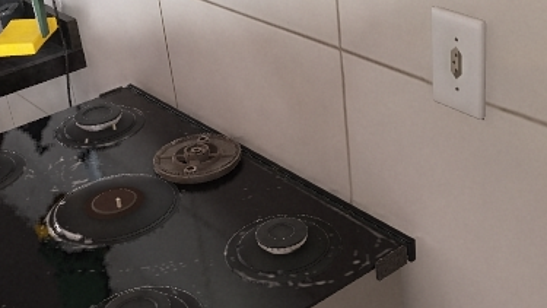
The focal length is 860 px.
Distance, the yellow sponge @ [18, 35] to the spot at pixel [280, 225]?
Roughly 60.2 centimetres
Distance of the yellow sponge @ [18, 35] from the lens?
Roughly 146.9 centimetres
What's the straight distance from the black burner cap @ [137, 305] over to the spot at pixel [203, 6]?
Roughly 53.7 centimetres
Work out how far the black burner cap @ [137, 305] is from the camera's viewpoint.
Roughly 106.3 centimetres
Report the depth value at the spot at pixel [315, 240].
Roughly 116.8 centimetres
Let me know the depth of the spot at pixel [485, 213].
Roughly 104.3 centimetres
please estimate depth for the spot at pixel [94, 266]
Roughly 119.0 centimetres
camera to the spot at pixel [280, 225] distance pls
Roughly 118.0 centimetres
